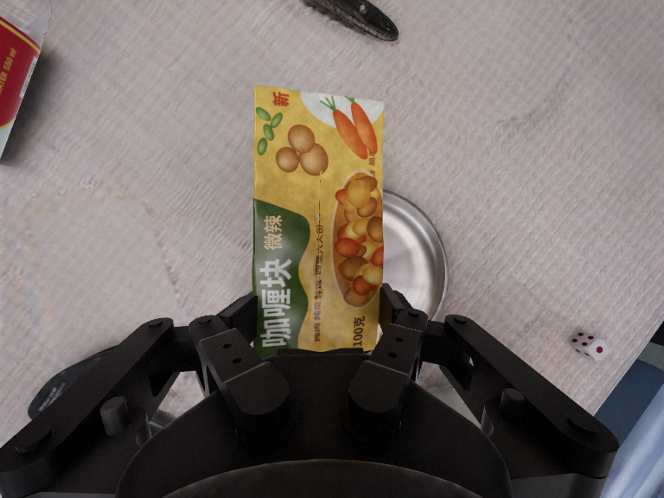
What's the depth to the small white die at pixel (596, 346)? Round it. Answer: 20cm
Does the point at (217, 341) lie farther from the camera than the point at (406, 107)? Answer: Nope
the point at (232, 62) vs the point at (379, 234), which is further away Answer: The point at (232, 62)
Q: distance between the small white die at pixel (596, 346) and the steel ladle at pixel (365, 11)? Round it. Answer: 33cm
